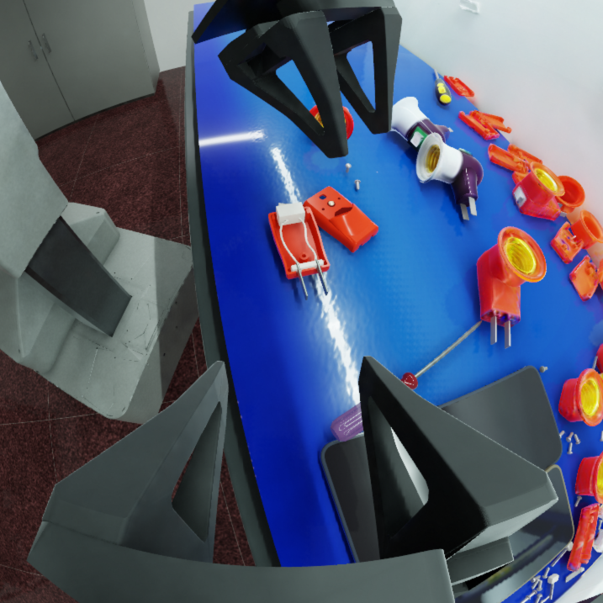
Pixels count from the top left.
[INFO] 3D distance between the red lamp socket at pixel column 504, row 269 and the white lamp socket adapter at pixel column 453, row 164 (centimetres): 10.4
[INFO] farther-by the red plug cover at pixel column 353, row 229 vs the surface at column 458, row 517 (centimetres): 16.9
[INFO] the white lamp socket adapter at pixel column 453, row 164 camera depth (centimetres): 22.3
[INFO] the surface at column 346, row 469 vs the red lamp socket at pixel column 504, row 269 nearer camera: surface at column 346, row 469
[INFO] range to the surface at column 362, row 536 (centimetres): 13.2
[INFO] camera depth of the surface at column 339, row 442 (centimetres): 15.7
